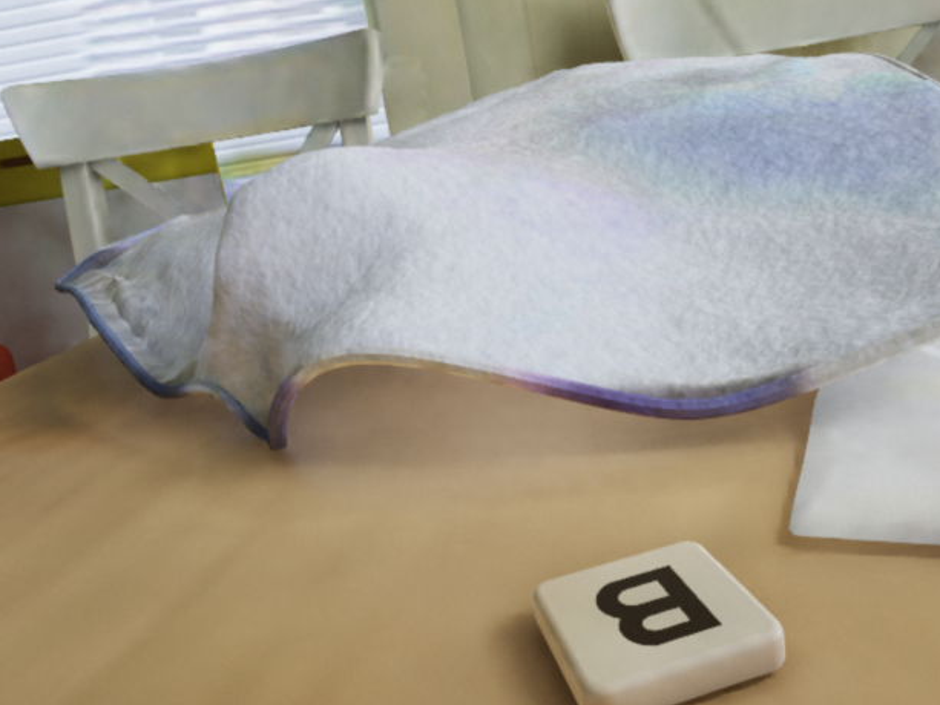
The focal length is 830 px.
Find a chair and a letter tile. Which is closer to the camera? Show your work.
Chair: at (105, 126), depth ≈ 94.2 cm
Letter tile: at (635, 644), depth ≈ 7.2 cm
Comparison: 7.2 < 94.2
Closer to the camera: letter tile
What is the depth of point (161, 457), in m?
0.153
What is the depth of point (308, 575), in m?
0.102
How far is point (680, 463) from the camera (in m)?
0.116
